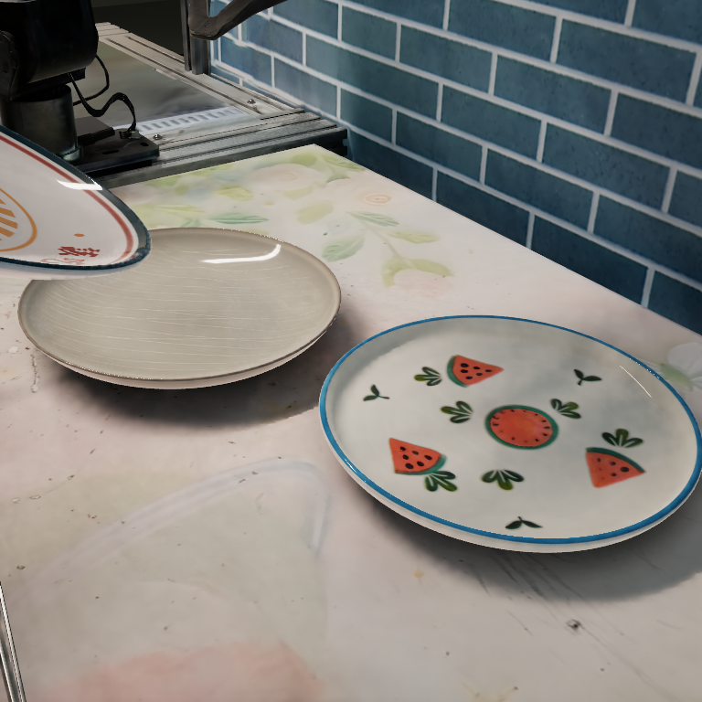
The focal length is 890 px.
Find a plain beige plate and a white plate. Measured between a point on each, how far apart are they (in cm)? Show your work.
Plain beige plate: pixel (169, 318), depth ≈ 59.2 cm
White plate: pixel (558, 475), depth ≈ 46.9 cm
Difference across the image ≈ 24.5 cm
Depth difference = 59.2 − 46.9 = 12.3 cm
Total distance = √(difference across the image² + depth difference²) = √(24.5² + 12.3²) = 27.4 cm
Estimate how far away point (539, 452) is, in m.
0.485
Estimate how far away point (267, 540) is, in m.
0.433
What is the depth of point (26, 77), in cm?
72.7
